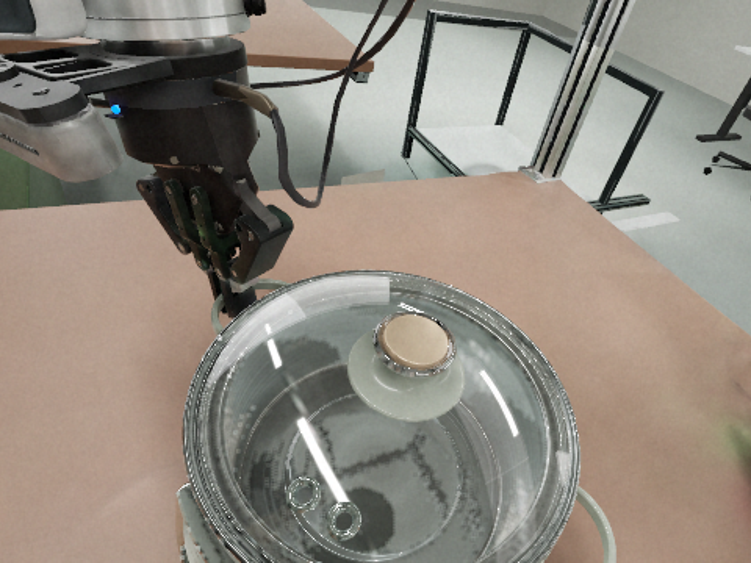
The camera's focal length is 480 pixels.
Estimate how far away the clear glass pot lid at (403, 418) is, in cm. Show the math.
Physical size: about 21.6 cm
Edges: (197, 418), (567, 418)
Size in pixels = 567 - 197 = 370 px
Depth = focal length * physical size / size in pixels = 480 * 21.6 / 370 = 28.0 cm
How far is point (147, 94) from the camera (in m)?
0.242
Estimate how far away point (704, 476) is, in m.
0.483
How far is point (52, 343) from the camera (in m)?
0.434
